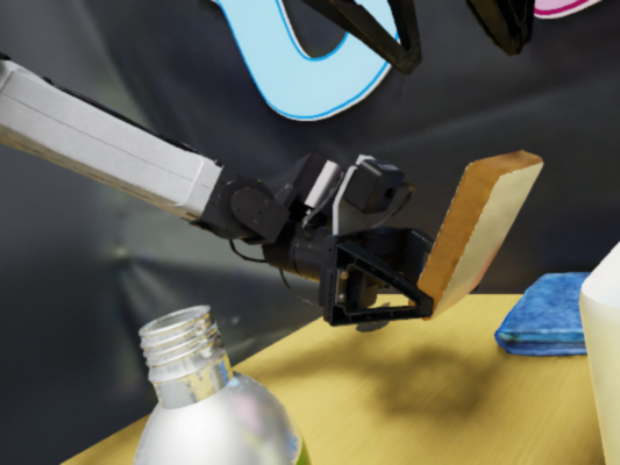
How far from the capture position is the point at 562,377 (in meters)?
0.357

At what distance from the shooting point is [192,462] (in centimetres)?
12.7

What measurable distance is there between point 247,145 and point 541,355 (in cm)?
59.4

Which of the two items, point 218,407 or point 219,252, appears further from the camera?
point 219,252

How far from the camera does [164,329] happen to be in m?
0.137

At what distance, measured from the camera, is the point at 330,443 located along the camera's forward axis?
36.5 centimetres

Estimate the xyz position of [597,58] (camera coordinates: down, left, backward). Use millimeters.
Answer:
(-181, -299, -375)

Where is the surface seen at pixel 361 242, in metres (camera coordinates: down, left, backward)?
(0.009, -0.047, -0.339)

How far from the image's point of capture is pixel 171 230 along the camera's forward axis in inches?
34.87

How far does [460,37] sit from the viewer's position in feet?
1.466

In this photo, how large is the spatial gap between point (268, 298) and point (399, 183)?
2.489ft

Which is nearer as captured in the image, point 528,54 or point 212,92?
point 528,54

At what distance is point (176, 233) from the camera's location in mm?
892

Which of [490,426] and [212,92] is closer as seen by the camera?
[490,426]

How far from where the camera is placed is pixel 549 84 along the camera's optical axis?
0.412 meters

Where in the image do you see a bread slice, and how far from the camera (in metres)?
(491,192), 0.219 metres

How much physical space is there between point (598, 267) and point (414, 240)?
0.673 ft

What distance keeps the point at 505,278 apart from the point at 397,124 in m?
0.326
